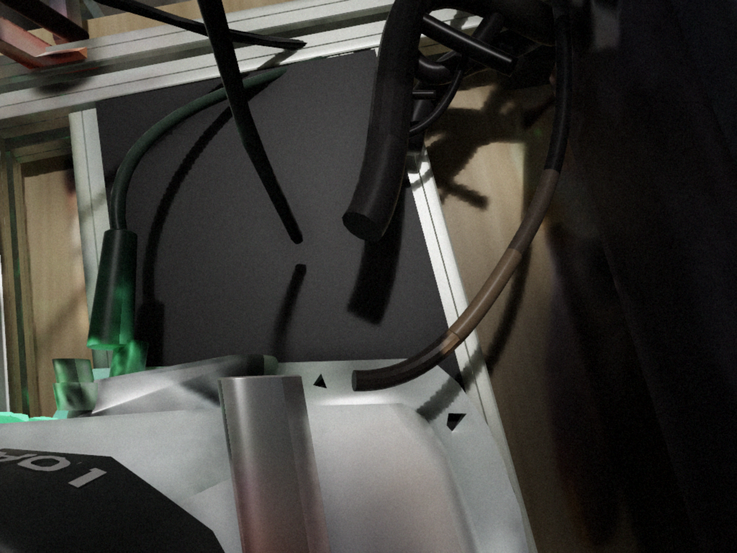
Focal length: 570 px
larger camera distance the point at (170, 187) or the black tube at (391, 139):
The point at (170, 187).
distance between the point at (311, 201) and the black tube at (391, 139):
6.5 centimeters.
lens-to-point at (316, 423) distance:
16.5 centimeters.
true distance the point at (316, 423) to the point at (610, 212):
18.7 centimeters.
measured distance the point at (170, 187) to the point at (34, 495):
17.9 centimeters.
the point at (34, 495) depth:
10.5 centimeters.
the point at (349, 418) distance from lens:
17.0 centimeters.
